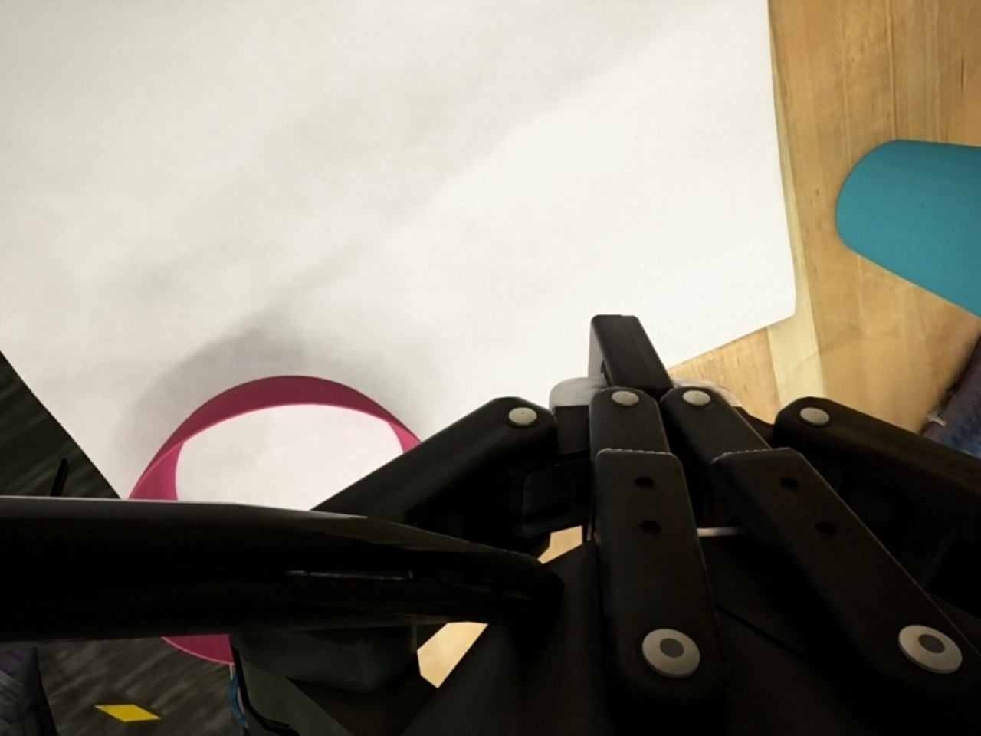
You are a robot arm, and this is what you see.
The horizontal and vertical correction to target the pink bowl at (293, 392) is 9.5 cm left and 4.8 cm down.
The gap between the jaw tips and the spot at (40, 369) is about 20.3 cm.
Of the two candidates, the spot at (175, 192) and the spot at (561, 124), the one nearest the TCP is the spot at (561, 124).
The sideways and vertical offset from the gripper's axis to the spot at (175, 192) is 13.1 cm left and 1.6 cm up.
